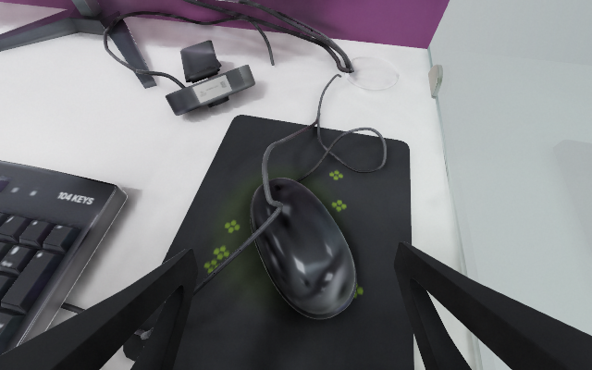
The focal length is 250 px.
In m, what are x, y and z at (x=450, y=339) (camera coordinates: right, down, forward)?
(0.053, 0.053, 0.086)

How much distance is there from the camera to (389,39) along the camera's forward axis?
0.34 meters

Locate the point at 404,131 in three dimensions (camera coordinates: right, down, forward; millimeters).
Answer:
(112, -55, 258)

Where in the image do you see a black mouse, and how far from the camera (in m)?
(325, 281), 0.151 m

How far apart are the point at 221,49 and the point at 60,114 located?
19.9 cm

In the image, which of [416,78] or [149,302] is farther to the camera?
[416,78]

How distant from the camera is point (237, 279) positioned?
0.591 feet

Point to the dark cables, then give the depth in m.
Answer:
(206,6), 0.322 m

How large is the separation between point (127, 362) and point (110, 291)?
0.05 metres

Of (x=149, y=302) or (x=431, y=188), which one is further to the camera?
(x=431, y=188)

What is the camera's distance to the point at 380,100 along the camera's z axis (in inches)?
11.16

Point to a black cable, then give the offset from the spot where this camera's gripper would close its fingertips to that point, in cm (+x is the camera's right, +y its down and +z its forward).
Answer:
(136, 70), offset (-17.1, -15.4, 15.8)

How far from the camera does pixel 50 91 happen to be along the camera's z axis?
293 millimetres

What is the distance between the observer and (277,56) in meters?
0.33

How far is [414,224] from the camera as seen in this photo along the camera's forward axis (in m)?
0.20

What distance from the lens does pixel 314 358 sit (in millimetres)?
156

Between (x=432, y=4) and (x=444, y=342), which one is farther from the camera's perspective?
(x=432, y=4)

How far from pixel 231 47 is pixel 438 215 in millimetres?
322

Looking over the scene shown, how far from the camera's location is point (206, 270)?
0.18 meters

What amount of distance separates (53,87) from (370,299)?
409mm
